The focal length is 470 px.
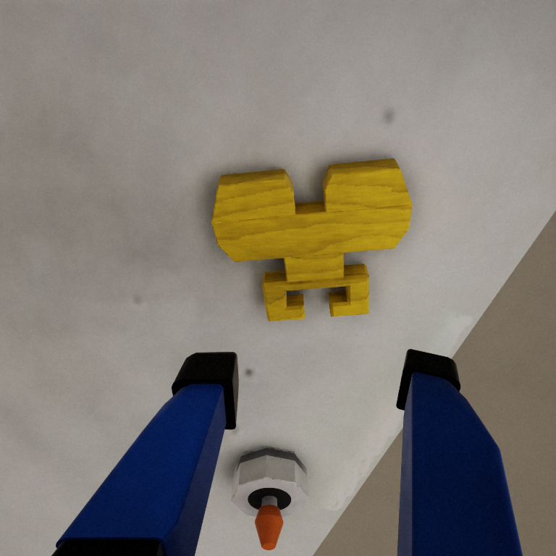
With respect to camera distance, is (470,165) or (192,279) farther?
(192,279)

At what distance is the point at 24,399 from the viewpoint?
0.171 metres

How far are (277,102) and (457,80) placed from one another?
0.041m

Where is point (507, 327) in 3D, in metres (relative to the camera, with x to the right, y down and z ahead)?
(0.076, 0.016, 0.155)

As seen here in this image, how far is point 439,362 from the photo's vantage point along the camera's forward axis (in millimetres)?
103

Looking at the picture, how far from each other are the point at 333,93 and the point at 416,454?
7.9 centimetres

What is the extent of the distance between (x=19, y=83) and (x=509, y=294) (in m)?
0.147

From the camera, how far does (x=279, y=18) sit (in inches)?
3.94

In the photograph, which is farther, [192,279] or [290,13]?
[192,279]

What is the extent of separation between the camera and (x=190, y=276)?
139 mm

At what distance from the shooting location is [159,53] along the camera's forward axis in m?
0.104

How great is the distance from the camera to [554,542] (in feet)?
0.774

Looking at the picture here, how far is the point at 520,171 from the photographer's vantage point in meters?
0.119

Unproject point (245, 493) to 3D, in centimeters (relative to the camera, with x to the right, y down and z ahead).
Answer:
(-1.3, 8.3, 18.0)

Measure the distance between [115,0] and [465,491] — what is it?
11.5 cm

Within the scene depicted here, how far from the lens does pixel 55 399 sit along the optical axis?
0.171 m

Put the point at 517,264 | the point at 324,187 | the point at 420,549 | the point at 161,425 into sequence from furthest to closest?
the point at 517,264 → the point at 324,187 → the point at 161,425 → the point at 420,549
